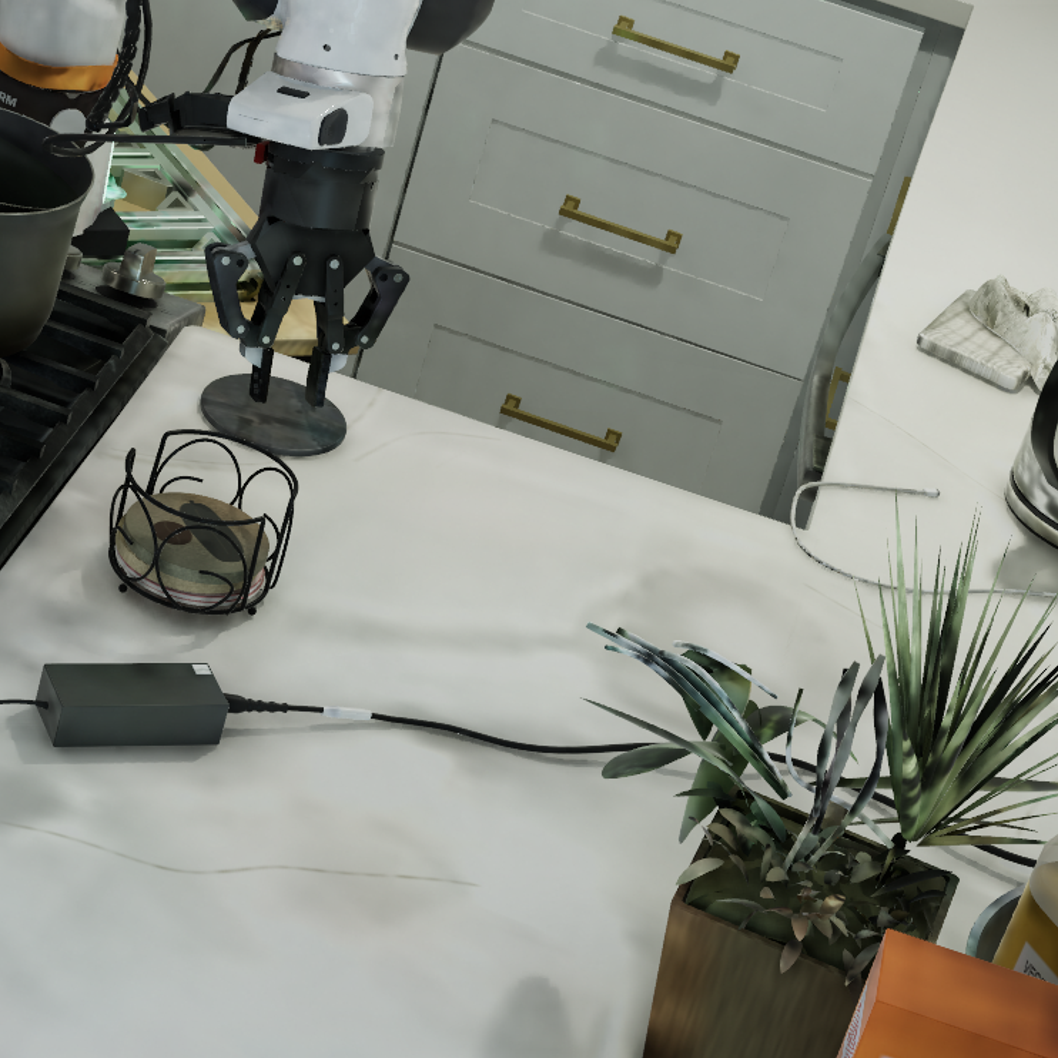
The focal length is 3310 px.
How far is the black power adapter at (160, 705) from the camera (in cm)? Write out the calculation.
True span: about 12.0 cm
Edges: (36, 705), (229, 705)
Apparent span = 229 - 36 = 193 px
Depth = focal length * true span / apparent span = 3310 * 12.0 / 193 = 205.8 cm
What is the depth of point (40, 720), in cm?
205.6
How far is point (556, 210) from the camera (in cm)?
394.3
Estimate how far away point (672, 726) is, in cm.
222.3
